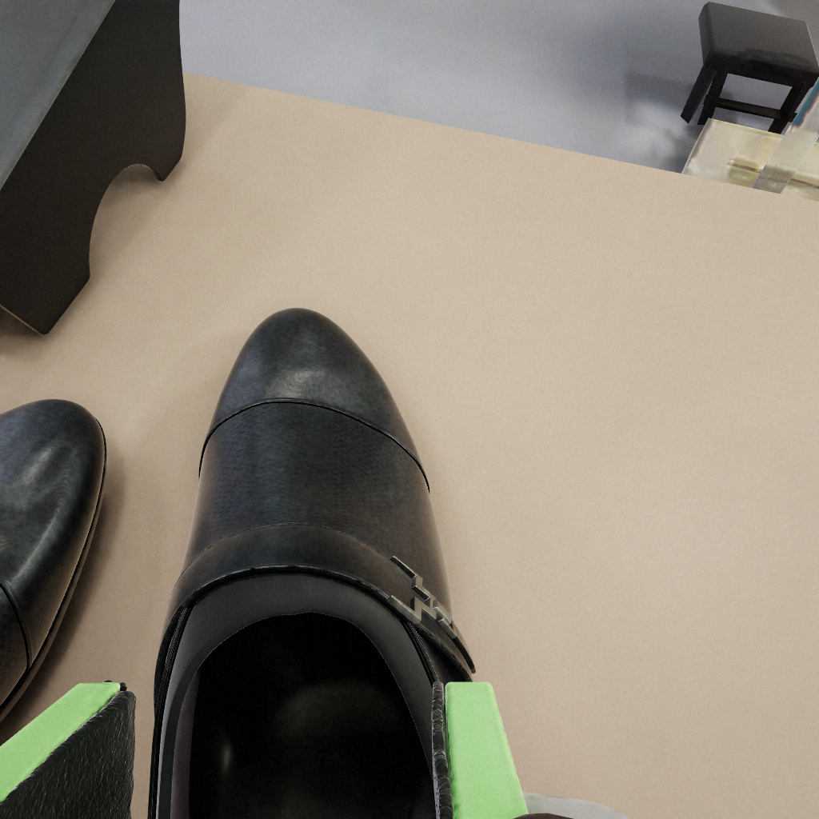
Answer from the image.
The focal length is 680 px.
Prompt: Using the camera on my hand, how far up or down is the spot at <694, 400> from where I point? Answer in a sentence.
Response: Measured in the wrist cam image, the spot at <694, 400>'s vertical distance from the end effector's aim line is 2.3 inches up.

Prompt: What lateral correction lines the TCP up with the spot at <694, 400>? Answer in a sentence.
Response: Seen from the wrist camera, the spot at <694, 400> is offset from the fingertips by 6.2 inches right.

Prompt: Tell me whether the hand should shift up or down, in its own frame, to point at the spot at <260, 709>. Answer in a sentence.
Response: In the tool frame, the vertical direction toward the spot at <260, 709> is down.

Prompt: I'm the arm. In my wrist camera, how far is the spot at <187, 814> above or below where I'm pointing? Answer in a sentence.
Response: The gripper's vertical error to the spot at <187, 814>, expressed in its own frame, is 2.1 inches down.

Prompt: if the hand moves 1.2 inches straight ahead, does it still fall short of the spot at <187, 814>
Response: yes

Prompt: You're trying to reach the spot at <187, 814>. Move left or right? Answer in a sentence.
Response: Relative to my fingers, the spot at <187, 814> is on my left.

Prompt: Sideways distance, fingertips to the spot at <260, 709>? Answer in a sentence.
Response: The lateral shift required before the jaws line up with the spot at <260, 709> is 1.1 inches left.

